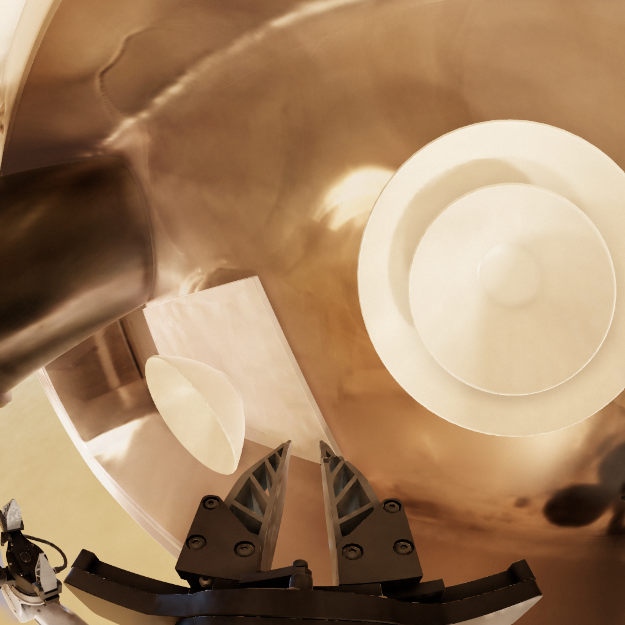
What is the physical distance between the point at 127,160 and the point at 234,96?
0.228 meters

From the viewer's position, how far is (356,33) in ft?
0.494

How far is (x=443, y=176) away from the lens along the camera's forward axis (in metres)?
0.127

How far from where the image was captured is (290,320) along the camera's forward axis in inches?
11.03

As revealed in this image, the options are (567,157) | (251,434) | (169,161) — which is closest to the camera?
(567,157)

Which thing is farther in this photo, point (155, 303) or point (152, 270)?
point (155, 303)

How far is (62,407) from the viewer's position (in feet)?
1.415

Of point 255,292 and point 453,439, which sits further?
point 255,292

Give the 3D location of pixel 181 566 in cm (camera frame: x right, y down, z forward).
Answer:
(-3.6, 7.0, 6.1)

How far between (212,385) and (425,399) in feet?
0.699

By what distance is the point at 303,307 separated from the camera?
0.266 metres

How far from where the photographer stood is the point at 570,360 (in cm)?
11.2

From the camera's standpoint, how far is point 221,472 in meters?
0.331

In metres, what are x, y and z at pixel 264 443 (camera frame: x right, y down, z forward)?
(-0.061, 0.168, 0.375)

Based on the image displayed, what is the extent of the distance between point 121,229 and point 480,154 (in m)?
0.373

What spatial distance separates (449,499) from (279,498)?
9.24 inches

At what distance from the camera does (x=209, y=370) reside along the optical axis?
0.316 meters
